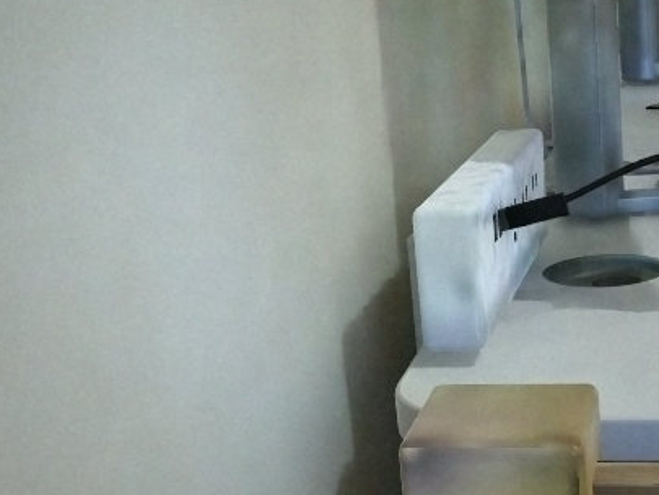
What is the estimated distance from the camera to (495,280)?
624 mm

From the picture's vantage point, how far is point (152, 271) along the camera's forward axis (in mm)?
431

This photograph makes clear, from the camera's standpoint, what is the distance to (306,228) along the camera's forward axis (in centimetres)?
58.7

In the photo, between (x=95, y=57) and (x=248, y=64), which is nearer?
(x=95, y=57)

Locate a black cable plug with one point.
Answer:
(510,214)

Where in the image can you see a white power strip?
[454, 298]

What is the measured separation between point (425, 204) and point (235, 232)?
0.12 m

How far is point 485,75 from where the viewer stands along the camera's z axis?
102.7 centimetres

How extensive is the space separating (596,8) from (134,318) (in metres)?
0.50

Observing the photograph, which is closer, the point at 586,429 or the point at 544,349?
the point at 586,429

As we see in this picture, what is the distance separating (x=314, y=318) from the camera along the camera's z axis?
1.948ft

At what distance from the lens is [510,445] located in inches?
16.74

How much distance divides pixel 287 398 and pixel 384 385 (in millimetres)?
158

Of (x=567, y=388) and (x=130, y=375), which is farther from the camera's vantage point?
(x=567, y=388)

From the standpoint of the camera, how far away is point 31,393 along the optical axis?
356 mm

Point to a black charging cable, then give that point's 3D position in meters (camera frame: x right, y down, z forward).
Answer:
[570,196], at (0.111, -0.024, 0.626)

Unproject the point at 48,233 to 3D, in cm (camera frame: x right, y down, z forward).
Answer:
(-7.5, -0.4, 36.8)

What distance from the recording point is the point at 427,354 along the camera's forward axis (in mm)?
630

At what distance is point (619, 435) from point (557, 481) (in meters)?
0.12

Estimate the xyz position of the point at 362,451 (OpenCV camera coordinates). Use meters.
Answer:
(0.016, 0.098, 0.659)
